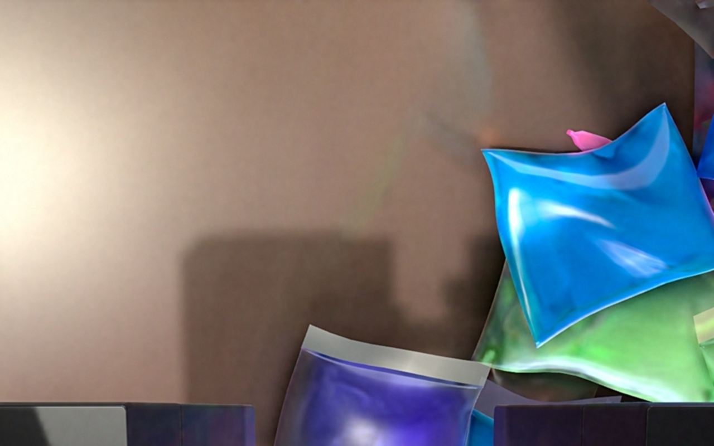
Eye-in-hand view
What distance is point x=397, y=151 from the camera at? (in millimetres) Tell me briefly.
The camera sees point x=397, y=151 at a depth of 225 millimeters.
What depth does the camera see point x=115, y=47 at? (in millimetres) Tell me briefly.
Point x=115, y=47 appears at a camera distance of 213 millimeters.
Would point x=228, y=165 be farther from the viewpoint than point x=234, y=418? Answer yes or no.
Yes
Distance of the small bright blue bag at x=630, y=200 from the lens? (in millimetres) Use a full sentence.
The estimated depth of the small bright blue bag at x=630, y=200 from the camera is 202 millimeters.
I need the actual distance from the small bright blue bag at x=630, y=200 to point x=397, y=151, not the on-screen one. (in millimetres) Use a full sentence.
The segment joining the small bright blue bag at x=630, y=200 and point x=397, y=151 has a length of 67 millimeters.
What's the distance from my viewpoint to point x=482, y=440? (in millimetres) Use a full sentence.
From the viewpoint of this photo, point x=482, y=440 is 226 millimeters away.
Is point x=312, y=218 in excess of 90 millimeters from the lens? Answer yes or no.
Yes
